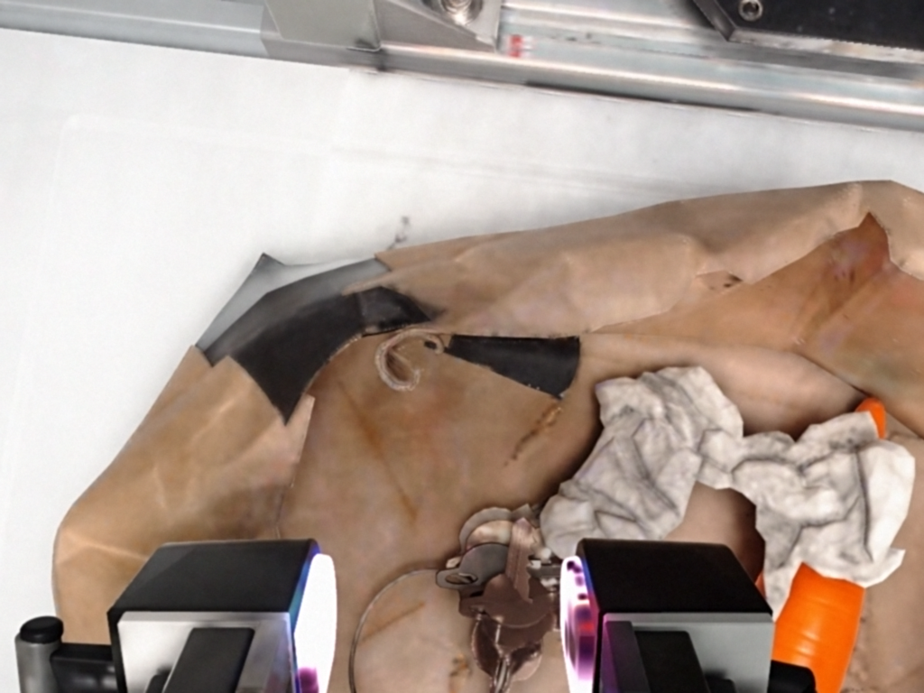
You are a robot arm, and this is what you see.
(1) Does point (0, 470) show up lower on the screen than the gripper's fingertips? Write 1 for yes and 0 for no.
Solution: 0
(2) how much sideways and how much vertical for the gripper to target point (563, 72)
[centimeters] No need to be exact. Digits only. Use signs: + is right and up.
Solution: [3, 8]
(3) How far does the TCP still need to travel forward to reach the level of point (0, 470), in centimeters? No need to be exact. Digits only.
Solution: 10
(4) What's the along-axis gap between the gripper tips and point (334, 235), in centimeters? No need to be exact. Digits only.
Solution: 14
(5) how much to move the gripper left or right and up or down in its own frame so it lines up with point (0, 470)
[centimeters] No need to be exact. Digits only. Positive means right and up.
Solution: [-14, -3]
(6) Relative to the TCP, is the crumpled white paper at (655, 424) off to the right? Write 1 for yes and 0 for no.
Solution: 1
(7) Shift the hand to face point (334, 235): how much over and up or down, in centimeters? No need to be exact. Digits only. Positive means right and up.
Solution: [-4, 3]
